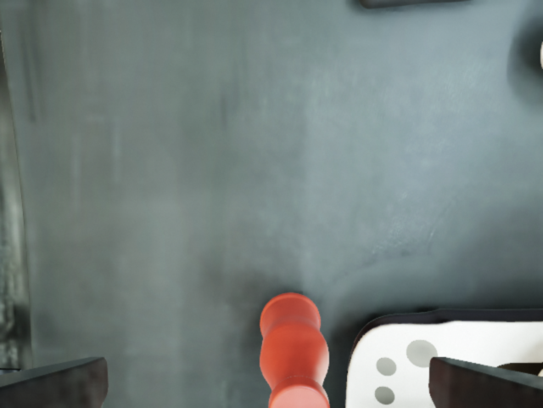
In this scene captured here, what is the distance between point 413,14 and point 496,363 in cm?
15.8

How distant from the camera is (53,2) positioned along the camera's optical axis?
0.635ft

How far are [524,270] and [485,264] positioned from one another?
2.0cm

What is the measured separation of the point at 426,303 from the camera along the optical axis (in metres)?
0.216

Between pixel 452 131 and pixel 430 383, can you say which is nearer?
pixel 430 383

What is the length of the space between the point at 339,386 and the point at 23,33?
0.228m

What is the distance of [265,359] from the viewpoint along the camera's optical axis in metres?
0.171

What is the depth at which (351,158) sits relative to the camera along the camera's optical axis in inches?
8.06

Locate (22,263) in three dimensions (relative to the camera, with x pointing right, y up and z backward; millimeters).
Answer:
(-124, -29, -214)

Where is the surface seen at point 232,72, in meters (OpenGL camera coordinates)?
(-0.018, 0.060, -0.198)

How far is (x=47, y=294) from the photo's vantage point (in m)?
0.214

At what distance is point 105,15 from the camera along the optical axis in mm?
195

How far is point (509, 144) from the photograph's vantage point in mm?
203

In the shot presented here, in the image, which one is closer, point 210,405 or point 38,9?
point 38,9

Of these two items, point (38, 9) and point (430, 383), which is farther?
point (38, 9)

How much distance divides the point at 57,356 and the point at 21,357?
2.0cm

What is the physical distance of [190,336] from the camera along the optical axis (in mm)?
219
